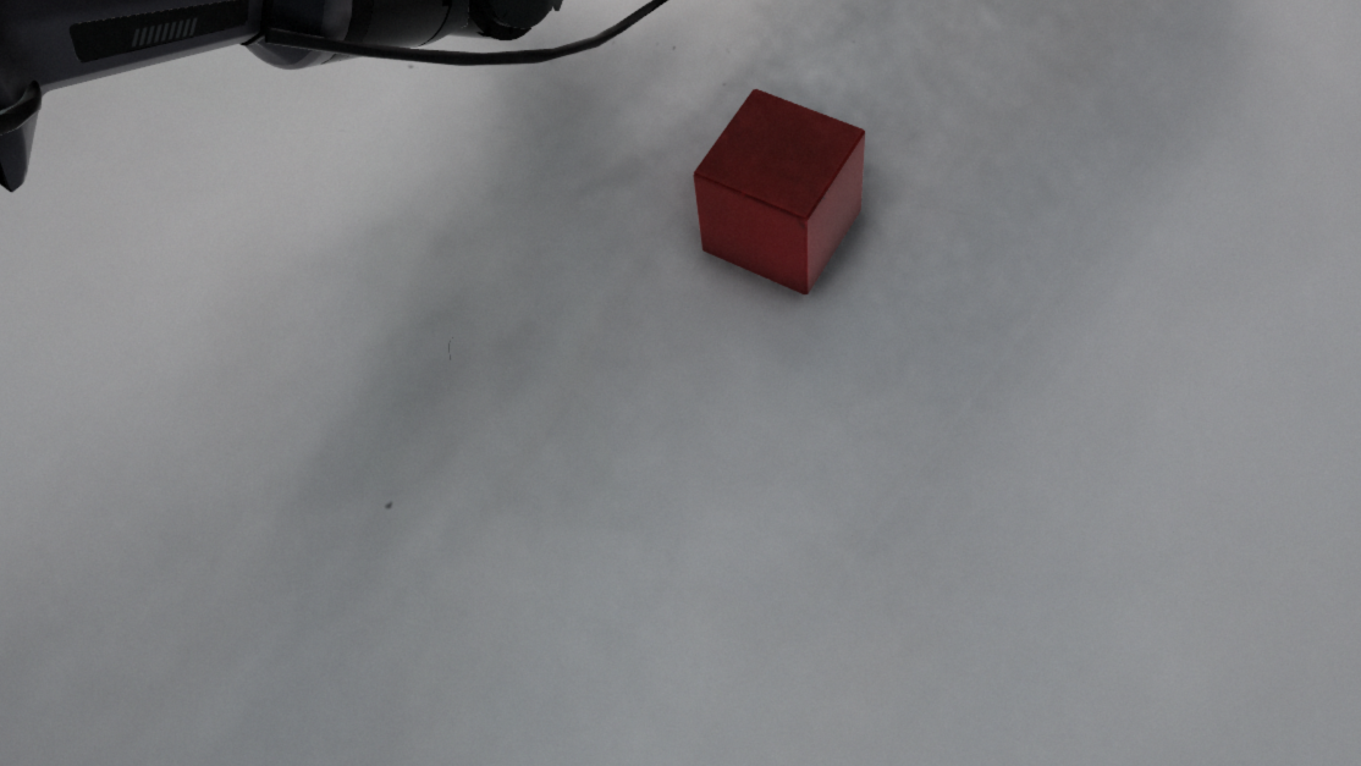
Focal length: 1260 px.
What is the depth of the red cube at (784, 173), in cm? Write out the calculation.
True span ≈ 6.9 cm
Opposite edges: (743, 268), (812, 110)
Apparent span = √((812 - 743)² + (268 - 110)²) = 172 px
Depth = focal length · true span / apparent span = 1260 · 6.9 / 172 = 50.5 cm
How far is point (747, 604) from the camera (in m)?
0.45
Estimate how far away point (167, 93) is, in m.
0.60
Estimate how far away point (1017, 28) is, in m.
0.57
